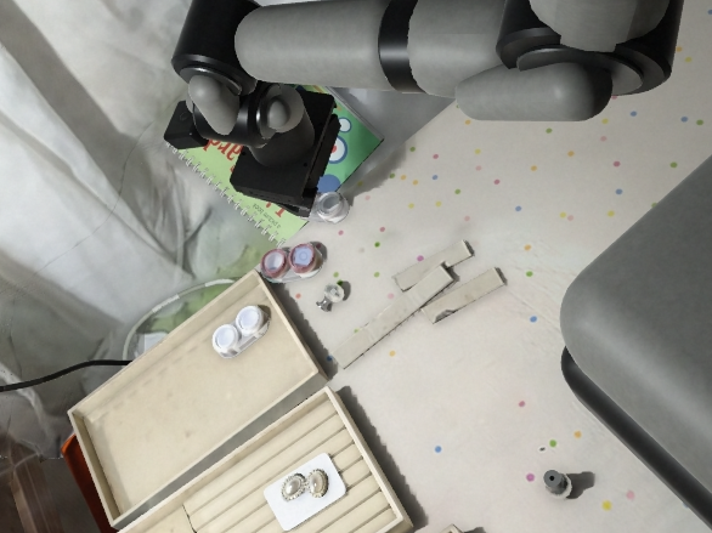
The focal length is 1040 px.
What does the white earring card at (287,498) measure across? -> Approx. 1.6 inches.
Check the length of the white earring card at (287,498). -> Approx. 2.4 inches.
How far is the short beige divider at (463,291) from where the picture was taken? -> Approx. 34.1 inches.
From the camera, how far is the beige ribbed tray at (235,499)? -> Approx. 33.7 inches.
